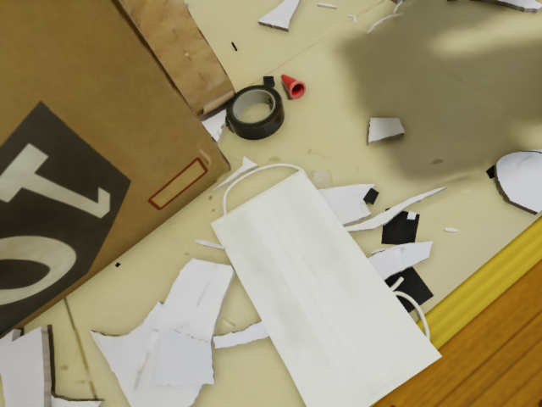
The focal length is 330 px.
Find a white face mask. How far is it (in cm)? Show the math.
Pixel: (325, 324)
Opposite edges: (259, 315), (367, 258)
Size in pixels = sqrt((367 - 259)^2 + (315 - 258)^2) = 122 px
True size ≈ 9.2 cm
Distance from the camera = focal length * true size / size in pixels = 330 * 9.2 / 122 = 24.9 cm
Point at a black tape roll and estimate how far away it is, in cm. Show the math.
Pixel: (262, 93)
Opposite edges: (230, 124), (281, 98)
Size in pixels = sqrt((281 - 230)^2 + (124 - 98)^2) = 57 px
True size ≈ 5.7 cm
Distance from the camera = focal length * true size / size in pixels = 330 * 5.7 / 57 = 33.0 cm
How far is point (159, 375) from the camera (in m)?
0.236
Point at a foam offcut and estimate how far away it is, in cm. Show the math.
Pixel: (406, 258)
Opposite edges: (375, 269), (432, 241)
Size in pixels = sqrt((432 - 375)^2 + (269 - 241)^2) = 64 px
True size ≈ 4.8 cm
Distance from the camera = focal length * true size / size in pixels = 330 * 4.8 / 64 = 24.8 cm
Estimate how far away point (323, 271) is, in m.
0.248
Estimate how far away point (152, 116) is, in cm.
21.6
